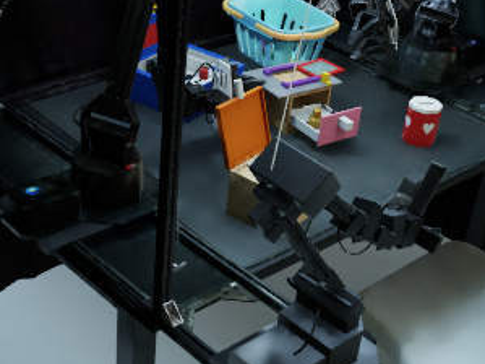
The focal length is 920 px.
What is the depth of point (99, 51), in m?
2.079
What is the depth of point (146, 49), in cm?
204.6
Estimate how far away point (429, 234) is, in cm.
136.6
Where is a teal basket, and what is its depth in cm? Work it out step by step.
Position in the image: (283, 47)
Opposite edges: (235, 32), (334, 18)
Size in pixels = sqrt((334 - 235)^2 + (32 - 18)^2) = 100 px
True size ≈ 25.1 cm
Depth = focal length * true size / size in pixels = 920 * 25.1 / 100 = 230.9 cm
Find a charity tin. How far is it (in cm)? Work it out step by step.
Position in the image: (424, 121)
Opposite edges: (416, 145), (427, 97)
Size in pixels = sqrt((427 - 416)^2 + (145 - 97)^2) = 49 px
True size ≈ 10.3 cm
Depth = focal length * true size / size in pixels = 920 * 10.3 / 49 = 193.4 cm
